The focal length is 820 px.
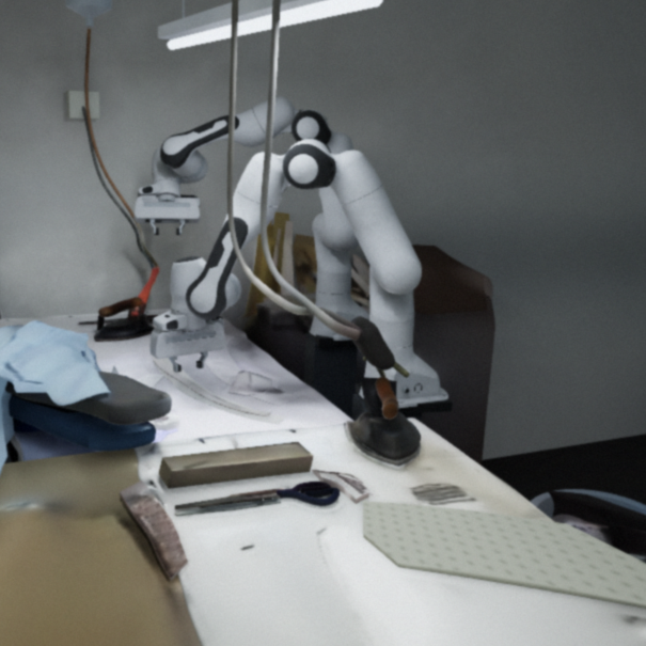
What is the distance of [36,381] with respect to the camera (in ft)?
5.223

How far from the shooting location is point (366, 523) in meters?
1.345

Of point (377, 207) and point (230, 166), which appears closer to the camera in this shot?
point (230, 166)

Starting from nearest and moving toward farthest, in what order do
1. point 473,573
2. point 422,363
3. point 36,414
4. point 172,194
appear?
1. point 473,573
2. point 36,414
3. point 422,363
4. point 172,194

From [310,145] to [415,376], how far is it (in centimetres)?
61.6

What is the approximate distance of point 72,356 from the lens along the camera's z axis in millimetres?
1755

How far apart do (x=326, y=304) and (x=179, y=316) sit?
65.1 cm

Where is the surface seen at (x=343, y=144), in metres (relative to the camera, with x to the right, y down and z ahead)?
(0.061, -0.538, 2.480)

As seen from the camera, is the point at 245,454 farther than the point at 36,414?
No

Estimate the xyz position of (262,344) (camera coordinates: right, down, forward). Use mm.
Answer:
(-221, 77, 2979)

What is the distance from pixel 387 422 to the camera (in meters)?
1.673

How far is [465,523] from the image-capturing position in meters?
1.355

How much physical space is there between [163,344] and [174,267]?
19.7 cm

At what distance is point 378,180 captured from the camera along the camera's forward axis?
193.7cm

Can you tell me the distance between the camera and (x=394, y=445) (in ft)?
5.198

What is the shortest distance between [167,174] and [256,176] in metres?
0.708

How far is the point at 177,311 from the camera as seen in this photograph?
81.55 inches
